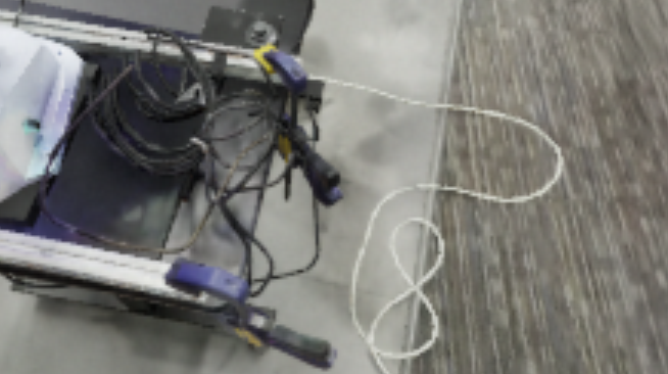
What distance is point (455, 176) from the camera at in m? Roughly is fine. Approx. 1.5 m.
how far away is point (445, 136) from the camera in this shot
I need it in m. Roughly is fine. Approx. 1.6 m.
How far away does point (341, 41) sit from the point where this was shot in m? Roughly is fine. Approx. 1.7 m.
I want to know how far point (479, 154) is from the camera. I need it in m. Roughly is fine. Approx. 1.5 m.
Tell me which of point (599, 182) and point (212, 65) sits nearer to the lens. Point (212, 65).
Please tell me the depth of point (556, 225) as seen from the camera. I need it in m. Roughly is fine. Approx. 1.5 m.
